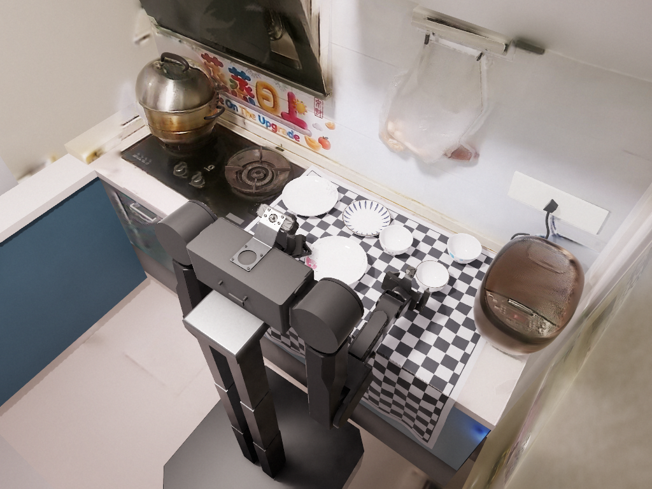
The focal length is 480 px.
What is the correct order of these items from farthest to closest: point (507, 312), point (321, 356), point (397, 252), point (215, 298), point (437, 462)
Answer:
point (437, 462)
point (397, 252)
point (507, 312)
point (215, 298)
point (321, 356)

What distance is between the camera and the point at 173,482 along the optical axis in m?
1.784

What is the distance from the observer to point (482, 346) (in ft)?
4.754

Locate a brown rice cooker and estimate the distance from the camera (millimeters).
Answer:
(530,319), 1283 millimeters

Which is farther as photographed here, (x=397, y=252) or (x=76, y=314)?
(x=76, y=314)

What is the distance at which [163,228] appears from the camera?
107.9 centimetres

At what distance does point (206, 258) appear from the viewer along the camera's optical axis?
1.000 meters

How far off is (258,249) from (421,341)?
689 mm

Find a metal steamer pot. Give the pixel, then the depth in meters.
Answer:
[175,106], 1.801 meters

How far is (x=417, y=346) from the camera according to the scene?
1452mm

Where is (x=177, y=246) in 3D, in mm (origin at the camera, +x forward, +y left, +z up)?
(1090, 339, -5)

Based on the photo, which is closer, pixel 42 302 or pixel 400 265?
pixel 400 265

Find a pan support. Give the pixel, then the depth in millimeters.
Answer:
[280, 177], 1870 millimeters

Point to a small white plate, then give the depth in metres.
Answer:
[354, 219], 1.772 metres

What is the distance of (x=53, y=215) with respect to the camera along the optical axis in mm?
1899

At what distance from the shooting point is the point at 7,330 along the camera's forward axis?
1.963 meters

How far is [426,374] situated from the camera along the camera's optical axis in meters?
1.394

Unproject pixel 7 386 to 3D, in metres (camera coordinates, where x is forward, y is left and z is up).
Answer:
(2.094, 1.399, -0.623)

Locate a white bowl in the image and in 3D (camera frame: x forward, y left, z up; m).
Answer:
[425,277], at (1.603, -0.336, -0.110)

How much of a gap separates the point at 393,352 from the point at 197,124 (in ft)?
3.830

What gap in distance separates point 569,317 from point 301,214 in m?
0.933

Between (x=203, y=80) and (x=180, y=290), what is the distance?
3.197 feet
